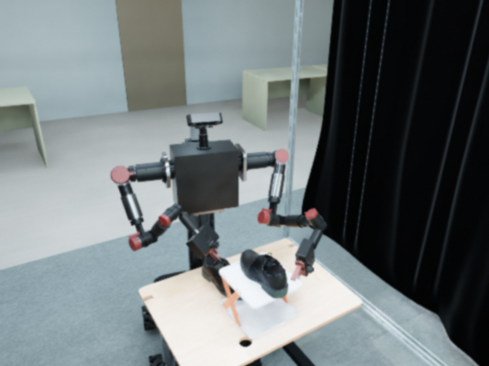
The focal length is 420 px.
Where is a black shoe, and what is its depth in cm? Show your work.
Location: (250, 264)
Endpoints: (256, 282), (277, 260)
Size in pixels = sqrt((277 - 256)^2 + (282 - 260)^2) = 30 px
True size ≈ 11.5 cm
Depth = focal length * true size / size in pixels = 420 * 11.5 / 30 = 161.0 cm
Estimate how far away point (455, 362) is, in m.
2.485
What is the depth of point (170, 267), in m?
3.138
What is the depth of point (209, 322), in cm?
167.3
